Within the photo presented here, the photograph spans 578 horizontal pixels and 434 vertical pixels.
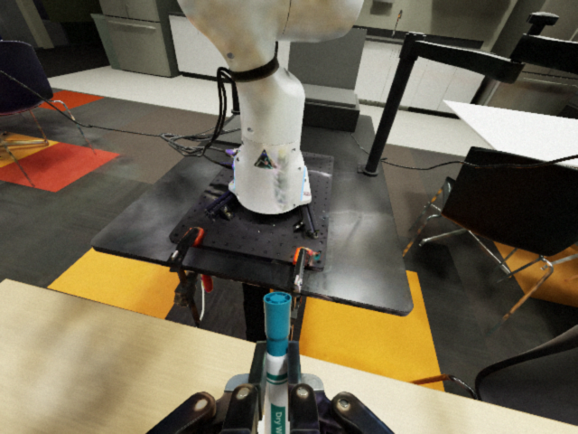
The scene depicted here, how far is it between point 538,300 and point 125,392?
1934 millimetres

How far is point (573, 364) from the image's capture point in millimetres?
512

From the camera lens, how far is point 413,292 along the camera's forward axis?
1310mm

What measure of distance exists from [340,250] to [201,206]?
31.7 centimetres

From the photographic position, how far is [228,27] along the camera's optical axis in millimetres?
289

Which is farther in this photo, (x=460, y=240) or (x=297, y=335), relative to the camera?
(x=460, y=240)

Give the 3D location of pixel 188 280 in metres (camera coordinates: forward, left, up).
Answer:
(0.451, 0.190, -0.120)

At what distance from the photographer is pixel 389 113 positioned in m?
0.607

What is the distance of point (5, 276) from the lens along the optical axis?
1172mm

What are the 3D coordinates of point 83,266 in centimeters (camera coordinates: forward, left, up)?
(125.0, 107.3, -25.7)

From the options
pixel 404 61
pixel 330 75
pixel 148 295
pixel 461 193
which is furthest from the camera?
pixel 148 295

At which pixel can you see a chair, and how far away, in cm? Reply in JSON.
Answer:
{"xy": [542, 208], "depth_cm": 83.4}

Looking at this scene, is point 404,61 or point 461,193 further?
point 461,193

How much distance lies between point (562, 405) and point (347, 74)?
1242 millimetres

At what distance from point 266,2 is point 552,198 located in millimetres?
1061

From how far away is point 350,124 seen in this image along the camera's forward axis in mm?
949

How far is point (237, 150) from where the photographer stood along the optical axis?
54.6cm

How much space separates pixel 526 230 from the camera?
90.5cm
